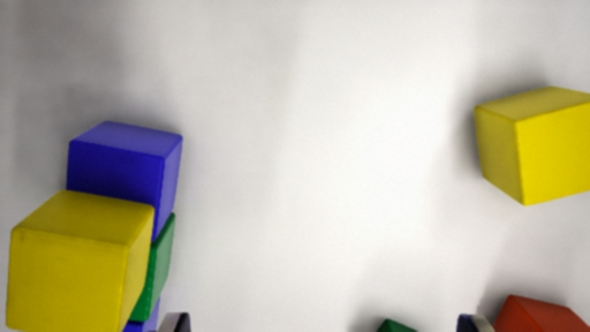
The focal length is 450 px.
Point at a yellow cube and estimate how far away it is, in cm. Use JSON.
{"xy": [520, 144], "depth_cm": 23.3}
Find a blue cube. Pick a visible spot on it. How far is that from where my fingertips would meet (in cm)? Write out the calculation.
Where the fingertips would meet: at (321, 311), depth ≈ 15.7 cm
Blue cube: at (108, 155), depth ≈ 22.8 cm
Forward = object depth − fingertip depth = 22.8 − 15.7 = 7.1 cm
Right of the fingertips ≈ -10.3 cm
Down from the fingertips ≈ -5.6 cm
Total distance = √(forward² + right² + down²) = √(7.1² + (-10.3)² + (-5.6)²) = 13.7 cm
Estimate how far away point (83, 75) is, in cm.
26.5
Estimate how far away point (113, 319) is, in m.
0.199
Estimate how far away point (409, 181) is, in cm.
29.1
